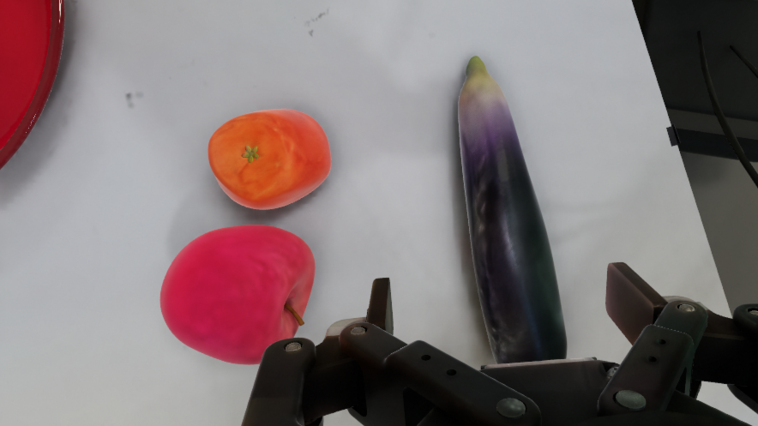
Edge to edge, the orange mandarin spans 0.06 metres.
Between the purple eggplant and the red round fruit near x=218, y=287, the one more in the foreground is the red round fruit.
